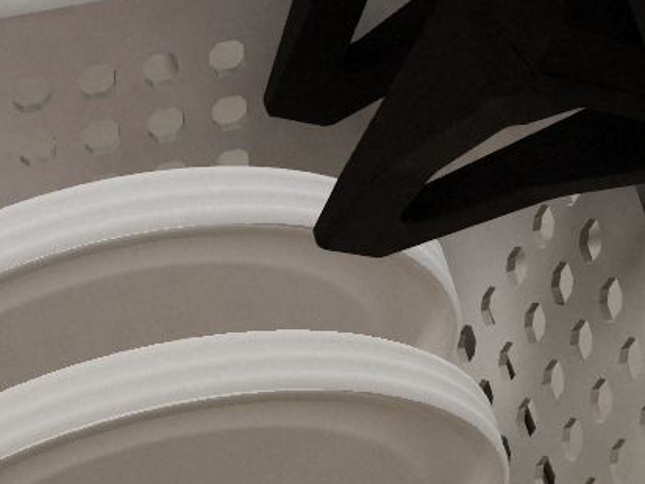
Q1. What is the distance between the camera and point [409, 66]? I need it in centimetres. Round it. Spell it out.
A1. Forty-five centimetres

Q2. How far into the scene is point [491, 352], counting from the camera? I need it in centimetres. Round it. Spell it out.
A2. Fifty-seven centimetres

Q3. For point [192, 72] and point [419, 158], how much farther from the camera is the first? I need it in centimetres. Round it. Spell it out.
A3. Eight centimetres

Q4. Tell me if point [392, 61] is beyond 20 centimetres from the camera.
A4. Yep

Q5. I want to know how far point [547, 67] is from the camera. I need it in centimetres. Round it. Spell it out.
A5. Forty-three centimetres

